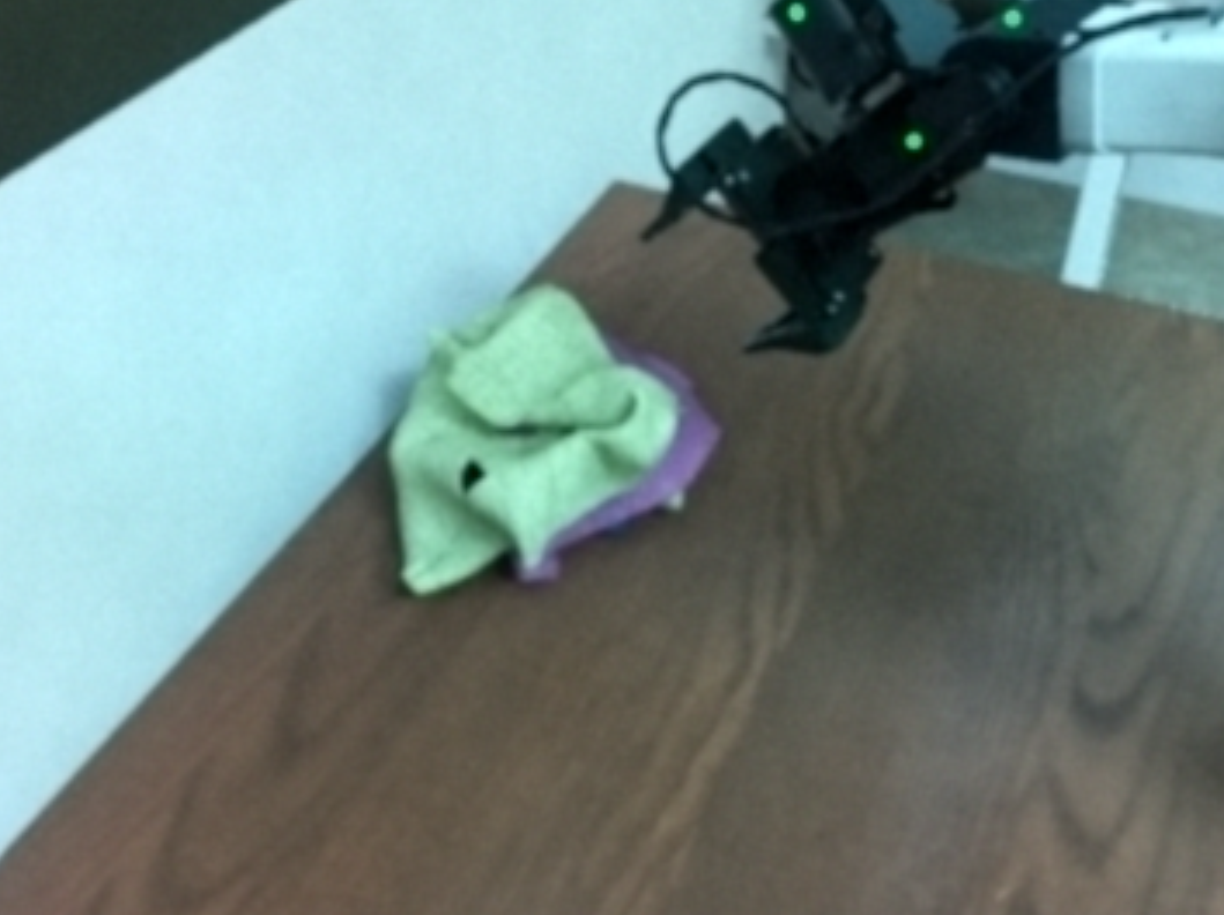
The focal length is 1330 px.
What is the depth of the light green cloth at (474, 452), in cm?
90.4
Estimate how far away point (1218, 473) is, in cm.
100.6
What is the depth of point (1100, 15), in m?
0.592
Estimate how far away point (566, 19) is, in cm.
112.8
